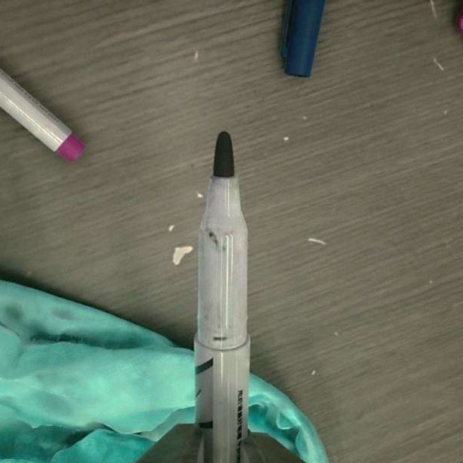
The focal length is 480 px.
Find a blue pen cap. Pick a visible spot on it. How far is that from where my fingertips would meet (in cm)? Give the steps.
Where the fingertips would meet: pixel (220, 420), depth ≈ 9.4 cm
Blue pen cap: pixel (295, 58), depth ≈ 18.7 cm
Forward = object depth - fingertip depth = 18.7 - 9.4 = 9.3 cm
Right of the fingertips ≈ 3.1 cm
Down from the fingertips ≈ -10.7 cm
Total distance = √(forward² + right² + down²) = √(9.3² + 3.1² + (-10.7)²) = 14.5 cm
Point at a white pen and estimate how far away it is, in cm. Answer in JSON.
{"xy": [220, 288], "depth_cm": 7.8}
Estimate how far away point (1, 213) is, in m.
0.187
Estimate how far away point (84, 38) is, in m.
0.177
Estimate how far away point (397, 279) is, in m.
0.241
